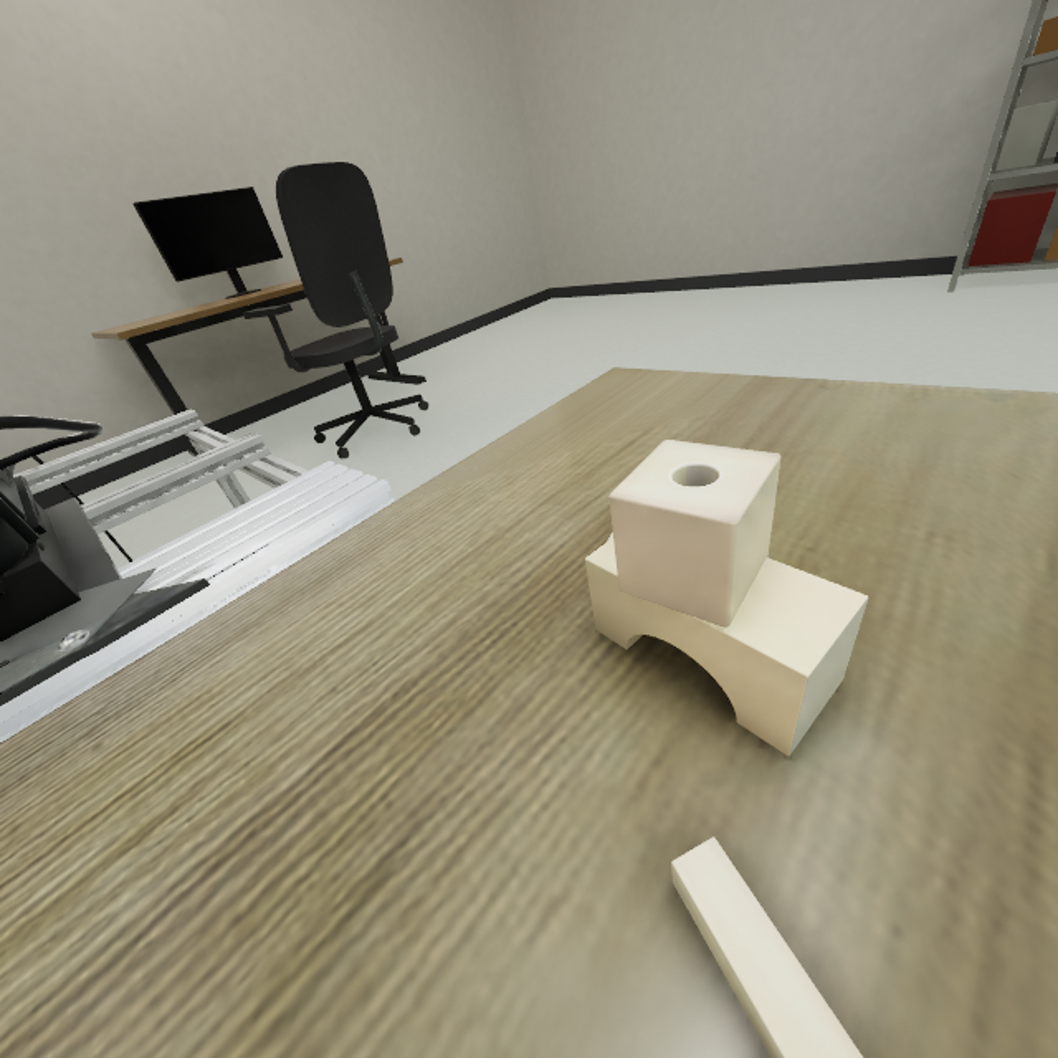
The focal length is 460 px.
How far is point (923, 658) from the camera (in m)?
0.123
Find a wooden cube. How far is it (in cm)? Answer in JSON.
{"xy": [680, 554], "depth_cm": 10.1}
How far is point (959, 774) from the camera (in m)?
0.100
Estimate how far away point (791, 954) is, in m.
0.076
